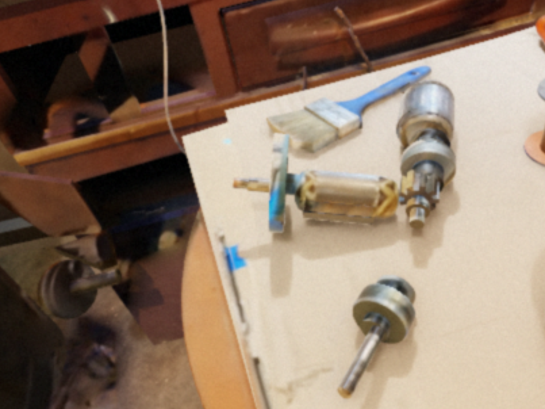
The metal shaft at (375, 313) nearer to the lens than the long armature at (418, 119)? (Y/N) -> Y.
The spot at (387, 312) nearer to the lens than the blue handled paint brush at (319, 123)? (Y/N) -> Y.
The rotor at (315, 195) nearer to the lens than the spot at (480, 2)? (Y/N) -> Y.
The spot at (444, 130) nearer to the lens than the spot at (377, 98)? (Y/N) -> Y.
